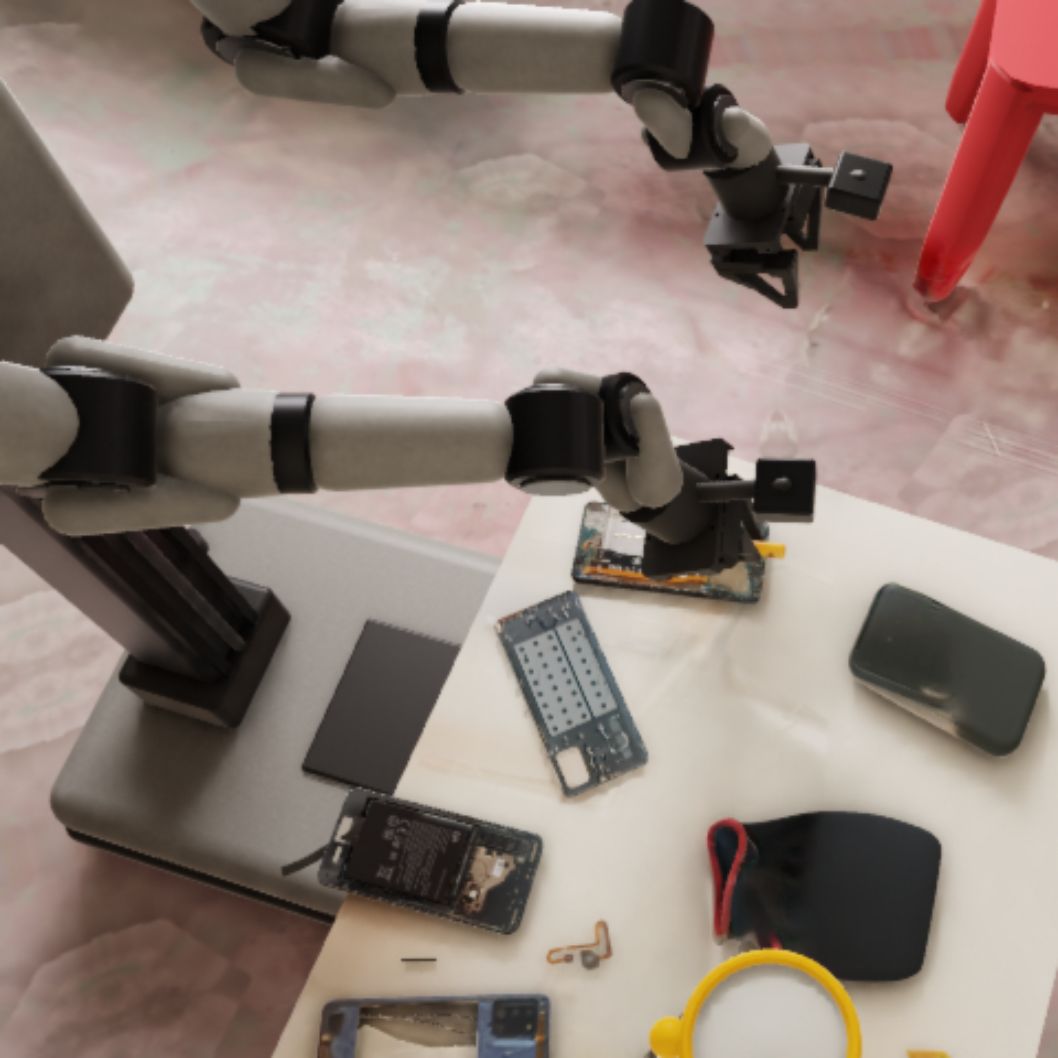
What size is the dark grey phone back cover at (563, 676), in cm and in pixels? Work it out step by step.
Physical size ≈ 15.6 cm
Endpoints: (533, 606), (608, 780)
Size in pixels = √((608 − 533)² + (780 − 606)²) = 189 px
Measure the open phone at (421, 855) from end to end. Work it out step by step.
Physical size ≈ 8.7 cm
Endpoints: (357, 838), (468, 868)
Size in pixels = √((468 − 357)² + (868 − 838)²) = 115 px
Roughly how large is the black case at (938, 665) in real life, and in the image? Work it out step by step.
Physical size ≈ 14.5 cm
Endpoints: (860, 626), (1031, 711)
Size in pixels = √((1031 − 860)² + (711 − 626)²) = 191 px
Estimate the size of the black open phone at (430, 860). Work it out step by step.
Physical size ≈ 15.5 cm
Endpoints: (333, 834), (531, 887)
Size in pixels = √((531 − 333)² + (887 − 834)²) = 205 px
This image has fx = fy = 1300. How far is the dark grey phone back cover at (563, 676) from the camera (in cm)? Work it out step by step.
Depth = focal length × physical size ÷ size in pixels = 1300 × 15.6 ÷ 189 = 107.3 cm
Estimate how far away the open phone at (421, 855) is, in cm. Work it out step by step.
Depth = focal length × physical size ÷ size in pixels = 1300 × 8.7 ÷ 115 = 98.3 cm
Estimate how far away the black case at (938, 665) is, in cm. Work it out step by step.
Depth = focal length × physical size ÷ size in pixels = 1300 × 14.5 ÷ 191 = 98.7 cm
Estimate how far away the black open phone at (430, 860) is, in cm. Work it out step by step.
Depth = focal length × physical size ÷ size in pixels = 1300 × 15.5 ÷ 205 = 98.3 cm
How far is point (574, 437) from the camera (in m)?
0.814
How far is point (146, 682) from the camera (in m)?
1.492
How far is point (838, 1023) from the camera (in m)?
0.732
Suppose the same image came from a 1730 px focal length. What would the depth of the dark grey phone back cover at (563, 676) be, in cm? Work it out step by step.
Depth = focal length × physical size ÷ size in pixels = 1730 × 15.6 ÷ 189 = 142.8 cm
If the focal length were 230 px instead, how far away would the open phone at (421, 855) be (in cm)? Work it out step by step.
Depth = focal length × physical size ÷ size in pixels = 230 × 8.7 ÷ 115 = 17.4 cm
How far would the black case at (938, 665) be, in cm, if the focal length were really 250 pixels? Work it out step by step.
Depth = focal length × physical size ÷ size in pixels = 250 × 14.5 ÷ 191 = 19.0 cm
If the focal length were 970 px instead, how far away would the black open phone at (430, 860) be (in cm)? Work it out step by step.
Depth = focal length × physical size ÷ size in pixels = 970 × 15.5 ÷ 205 = 73.3 cm
